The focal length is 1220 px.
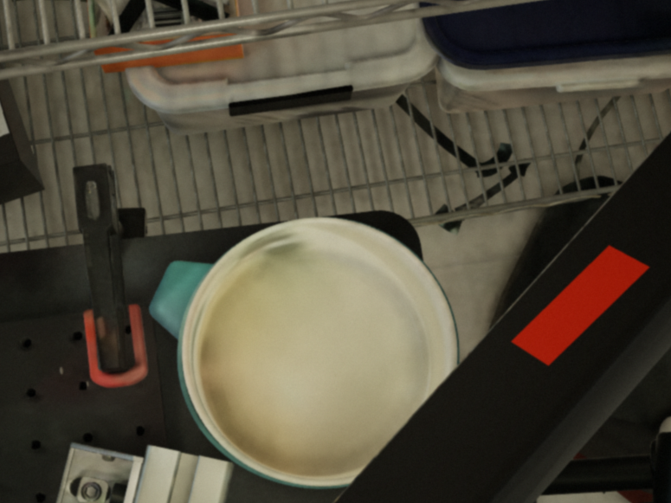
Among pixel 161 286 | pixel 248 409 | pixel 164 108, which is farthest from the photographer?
pixel 164 108

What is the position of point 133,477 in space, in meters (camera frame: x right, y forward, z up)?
(-0.092, 0.553, -0.103)

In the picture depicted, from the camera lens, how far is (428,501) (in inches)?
12.35

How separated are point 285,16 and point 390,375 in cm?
21.8

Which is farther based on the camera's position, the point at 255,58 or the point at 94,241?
the point at 255,58

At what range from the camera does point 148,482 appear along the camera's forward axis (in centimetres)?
55.2

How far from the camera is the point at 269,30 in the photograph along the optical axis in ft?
2.343

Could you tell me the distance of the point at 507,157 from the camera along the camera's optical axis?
1.430 m

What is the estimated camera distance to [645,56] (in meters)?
1.153

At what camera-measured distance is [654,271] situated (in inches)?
12.71

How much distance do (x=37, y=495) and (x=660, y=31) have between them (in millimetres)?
773

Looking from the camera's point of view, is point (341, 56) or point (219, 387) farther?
point (341, 56)

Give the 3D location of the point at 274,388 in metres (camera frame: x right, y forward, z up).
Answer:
(-0.031, 0.614, -0.069)

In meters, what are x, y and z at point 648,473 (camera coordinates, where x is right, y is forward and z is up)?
(0.138, 0.542, -0.098)

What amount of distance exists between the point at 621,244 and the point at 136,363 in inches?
12.65

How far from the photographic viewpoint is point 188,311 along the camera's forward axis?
1.854 feet

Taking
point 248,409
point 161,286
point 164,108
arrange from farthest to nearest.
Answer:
point 164,108, point 248,409, point 161,286

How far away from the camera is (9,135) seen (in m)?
1.159

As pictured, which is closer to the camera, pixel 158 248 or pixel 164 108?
pixel 158 248

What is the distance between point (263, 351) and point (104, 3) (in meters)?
0.550

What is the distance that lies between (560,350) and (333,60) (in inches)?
33.52

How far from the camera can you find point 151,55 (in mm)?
713

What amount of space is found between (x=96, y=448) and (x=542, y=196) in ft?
2.672
